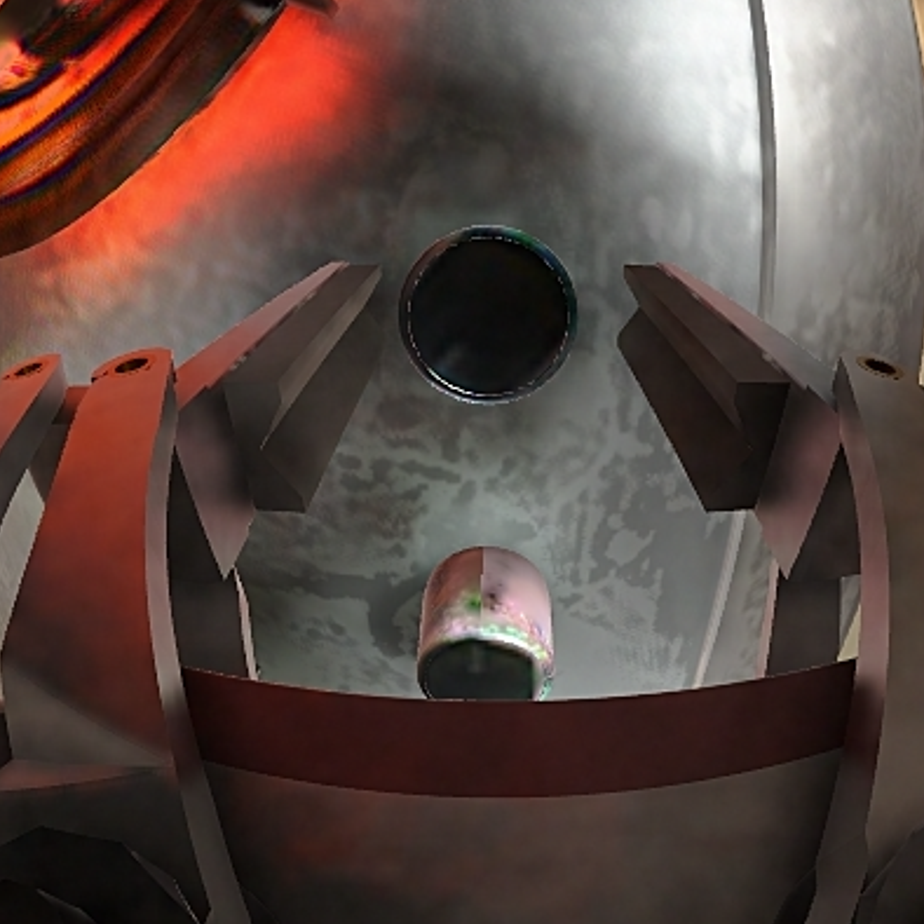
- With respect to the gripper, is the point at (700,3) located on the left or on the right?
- right
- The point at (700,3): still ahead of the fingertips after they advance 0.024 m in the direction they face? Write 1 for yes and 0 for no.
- 1
